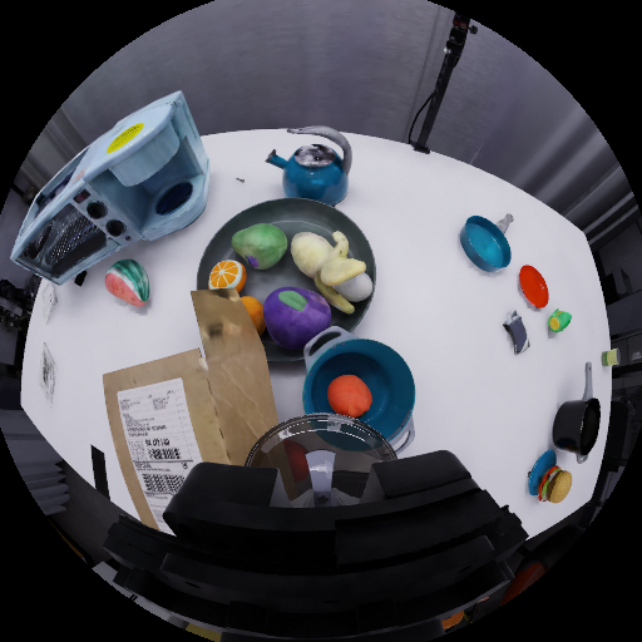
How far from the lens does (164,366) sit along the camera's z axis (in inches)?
7.34

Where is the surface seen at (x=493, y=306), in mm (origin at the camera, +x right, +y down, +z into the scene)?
(298, -25, 325)

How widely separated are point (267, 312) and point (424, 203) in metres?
0.356

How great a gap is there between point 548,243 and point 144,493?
2.951ft

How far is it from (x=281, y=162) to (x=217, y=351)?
32.1 cm

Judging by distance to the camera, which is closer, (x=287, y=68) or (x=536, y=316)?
(x=536, y=316)

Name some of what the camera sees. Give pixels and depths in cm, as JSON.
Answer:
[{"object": "purple toy food", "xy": [301, 319], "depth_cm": 24.5}, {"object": "red plate", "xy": [532, 277], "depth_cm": 34.0}, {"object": "blue kettle", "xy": [326, 181], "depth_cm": 31.7}, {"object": "black pan", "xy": [568, 410], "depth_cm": 23.7}]

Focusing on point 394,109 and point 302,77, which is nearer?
point 302,77

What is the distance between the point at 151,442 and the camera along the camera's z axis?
165 mm

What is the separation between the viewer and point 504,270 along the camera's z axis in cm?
34.4

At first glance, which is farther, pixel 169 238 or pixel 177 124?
pixel 169 238

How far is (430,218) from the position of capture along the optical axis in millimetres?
366

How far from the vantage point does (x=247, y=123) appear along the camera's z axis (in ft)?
2.568

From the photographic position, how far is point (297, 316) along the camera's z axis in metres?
0.245

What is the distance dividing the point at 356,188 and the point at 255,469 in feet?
1.458

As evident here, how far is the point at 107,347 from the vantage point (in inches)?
11.85

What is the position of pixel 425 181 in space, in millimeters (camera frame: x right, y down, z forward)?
(220, -293, 393)

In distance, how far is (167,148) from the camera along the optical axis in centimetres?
20.8
